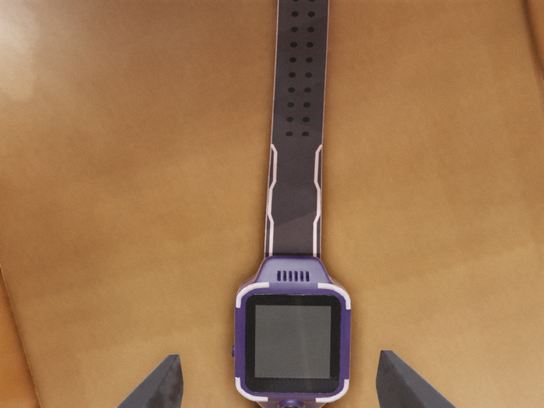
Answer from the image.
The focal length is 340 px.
<question>Looking at this photo, what's the depth of the purple smartwatch at (289, 341)?
[A] 13 millimetres
[B] 118 millimetres
[C] 27 millimetres
[D] 57 millimetres</question>
<answer>[B]</answer>
<question>Need depth of the spot at (244, 142) from the camera.
[A] 60 millimetres
[B] 130 millimetres
[C] 27 millimetres</question>
<answer>[B]</answer>
<question>What is the depth value of the spot at (152, 270)?
[A] 133 millimetres
[B] 299 millimetres
[C] 89 millimetres
[D] 199 millimetres</question>
<answer>[A]</answer>
<question>What's the depth to the spot at (468, 398)?
[A] 44 millimetres
[B] 77 millimetres
[C] 235 millimetres
[D] 134 millimetres</question>
<answer>[D]</answer>
<question>Distance of the spot at (448, 158) from the lens?
[A] 526 millimetres
[B] 262 millimetres
[C] 130 millimetres
[D] 65 millimetres</question>
<answer>[C]</answer>
